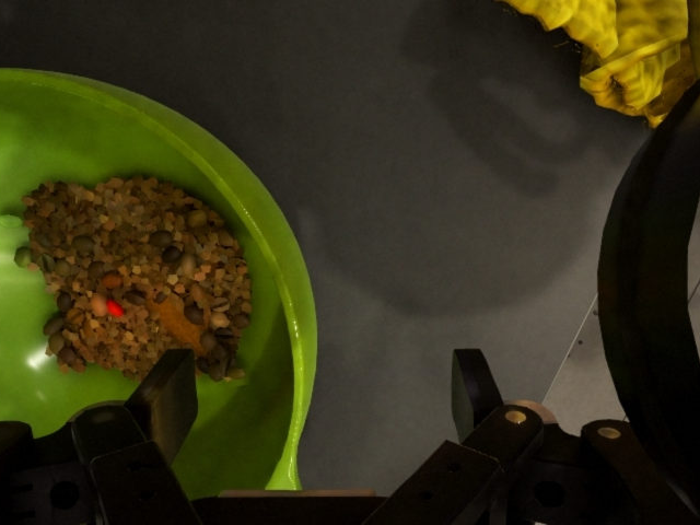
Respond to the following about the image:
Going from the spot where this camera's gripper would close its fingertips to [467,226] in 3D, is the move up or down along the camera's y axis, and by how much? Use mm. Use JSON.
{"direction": "up", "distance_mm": 47}

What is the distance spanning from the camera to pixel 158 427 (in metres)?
0.150

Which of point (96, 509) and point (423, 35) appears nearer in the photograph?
point (96, 509)

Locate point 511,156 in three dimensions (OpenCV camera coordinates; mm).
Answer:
(68, -45, 261)

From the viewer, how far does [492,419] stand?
0.130m

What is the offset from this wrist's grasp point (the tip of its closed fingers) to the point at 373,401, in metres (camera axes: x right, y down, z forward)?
(0.018, 0.036, 0.114)

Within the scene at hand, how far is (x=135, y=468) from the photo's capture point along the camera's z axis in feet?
0.365

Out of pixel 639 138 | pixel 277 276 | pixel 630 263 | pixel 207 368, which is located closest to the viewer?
pixel 630 263

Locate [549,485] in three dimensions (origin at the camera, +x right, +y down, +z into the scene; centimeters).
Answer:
(4.3, 4.8, 13.3)

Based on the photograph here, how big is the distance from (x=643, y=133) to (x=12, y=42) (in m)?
0.277

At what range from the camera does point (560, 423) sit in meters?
1.200

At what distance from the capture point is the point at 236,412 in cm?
28.8

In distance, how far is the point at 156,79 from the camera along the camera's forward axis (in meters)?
0.279

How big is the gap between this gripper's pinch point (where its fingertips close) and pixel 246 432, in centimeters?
10.7

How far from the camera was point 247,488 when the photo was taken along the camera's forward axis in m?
0.249

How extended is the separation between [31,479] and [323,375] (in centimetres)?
18.2

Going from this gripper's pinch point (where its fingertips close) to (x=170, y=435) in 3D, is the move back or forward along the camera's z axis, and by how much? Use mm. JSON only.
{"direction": "back", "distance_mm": 30}

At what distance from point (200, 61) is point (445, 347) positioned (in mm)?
168

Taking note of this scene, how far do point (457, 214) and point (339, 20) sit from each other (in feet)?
0.314

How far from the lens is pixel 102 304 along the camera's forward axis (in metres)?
0.290

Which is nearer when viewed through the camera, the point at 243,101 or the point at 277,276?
the point at 277,276

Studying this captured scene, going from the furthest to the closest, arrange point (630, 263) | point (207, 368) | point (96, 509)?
point (207, 368), point (96, 509), point (630, 263)

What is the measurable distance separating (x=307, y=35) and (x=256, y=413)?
0.542 feet

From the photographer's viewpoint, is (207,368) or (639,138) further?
(207,368)

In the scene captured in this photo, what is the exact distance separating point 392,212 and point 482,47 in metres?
0.078

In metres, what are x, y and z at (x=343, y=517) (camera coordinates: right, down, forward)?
(-0.001, 0.044, 0.107)

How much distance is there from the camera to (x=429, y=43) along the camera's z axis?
25.5 centimetres
